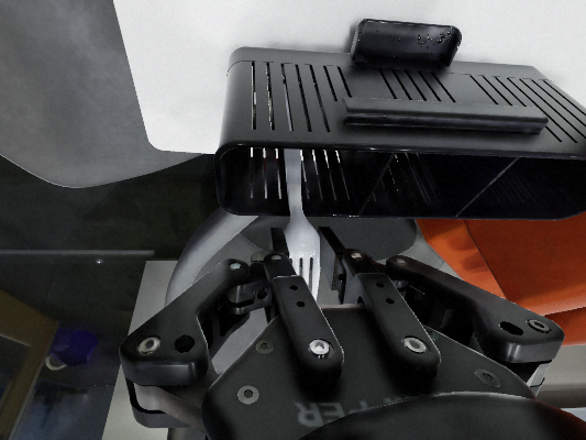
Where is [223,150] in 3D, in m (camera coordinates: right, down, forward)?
(-0.035, -0.035, 0.136)

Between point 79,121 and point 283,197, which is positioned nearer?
point 283,197

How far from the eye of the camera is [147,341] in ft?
0.24

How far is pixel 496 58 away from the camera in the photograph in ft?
0.77

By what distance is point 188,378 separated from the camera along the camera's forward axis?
7.1cm

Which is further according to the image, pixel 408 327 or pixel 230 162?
pixel 230 162

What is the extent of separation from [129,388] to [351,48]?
242 millimetres

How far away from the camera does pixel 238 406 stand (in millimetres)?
62

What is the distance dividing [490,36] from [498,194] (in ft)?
0.39

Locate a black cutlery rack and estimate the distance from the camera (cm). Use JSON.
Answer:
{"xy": [573, 167], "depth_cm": 22.1}

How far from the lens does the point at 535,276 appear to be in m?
0.44

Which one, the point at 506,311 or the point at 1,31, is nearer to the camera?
the point at 506,311

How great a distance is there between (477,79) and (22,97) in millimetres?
647

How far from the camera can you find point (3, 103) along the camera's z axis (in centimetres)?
43.6

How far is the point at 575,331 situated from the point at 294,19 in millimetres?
623

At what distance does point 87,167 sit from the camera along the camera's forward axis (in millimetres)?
570

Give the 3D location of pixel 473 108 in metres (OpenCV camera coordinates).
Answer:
(0.103, -0.065, 0.169)

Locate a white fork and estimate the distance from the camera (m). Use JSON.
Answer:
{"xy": [298, 238], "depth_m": 0.163}

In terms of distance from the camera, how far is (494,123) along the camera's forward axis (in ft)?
0.55
